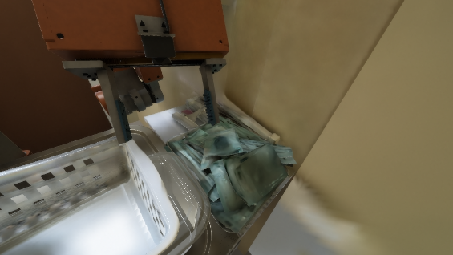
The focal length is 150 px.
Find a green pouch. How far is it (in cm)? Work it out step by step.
Pixel: (254, 184)
Endpoints: (246, 153), (266, 193)
Span in pixels = sqrt((266 - 246)^2 + (193 - 153)^2) = 45 px
Real span: about 9.9 cm
Distance from the camera = focal length * real span / span in pixels = 150 * 9.9 / 45 = 33.0 cm
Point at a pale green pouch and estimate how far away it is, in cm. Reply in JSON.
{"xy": [226, 188], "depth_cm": 32.2}
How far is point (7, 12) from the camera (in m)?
1.01
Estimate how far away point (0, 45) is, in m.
1.05
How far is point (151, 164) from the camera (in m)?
0.21
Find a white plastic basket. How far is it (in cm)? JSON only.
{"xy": [55, 231], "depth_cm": 19.9}
